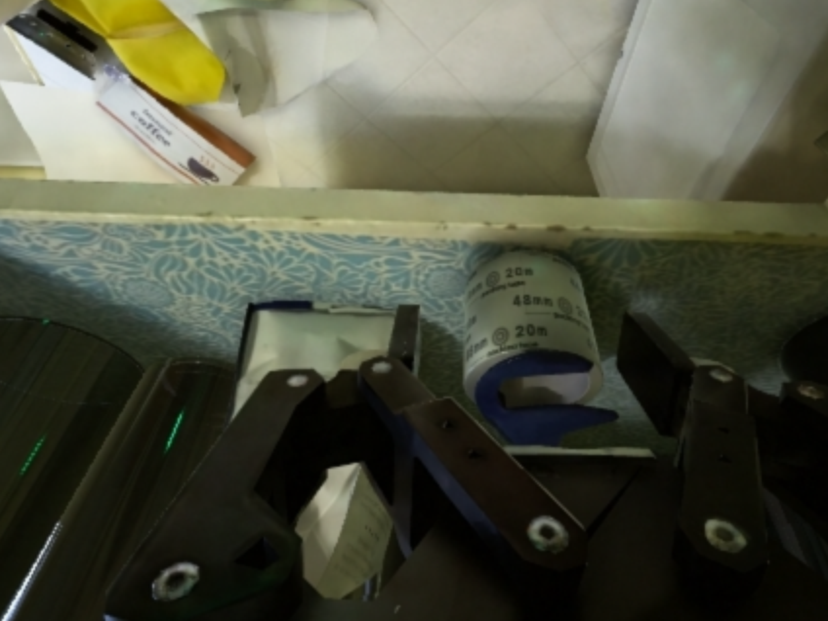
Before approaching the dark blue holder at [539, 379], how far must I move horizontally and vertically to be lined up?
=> Move 1.7 cm to the right and 4.0 cm down to align with the dark blue holder at [539, 379].
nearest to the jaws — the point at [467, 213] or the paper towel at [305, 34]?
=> The point at [467, 213] is the nearer one.
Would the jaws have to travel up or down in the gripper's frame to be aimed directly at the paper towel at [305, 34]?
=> In the end effector's frame, pointing straight at the paper towel at [305, 34] requires the gripper to move up.
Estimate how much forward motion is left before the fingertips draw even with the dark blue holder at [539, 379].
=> Approx. 3.0 cm.
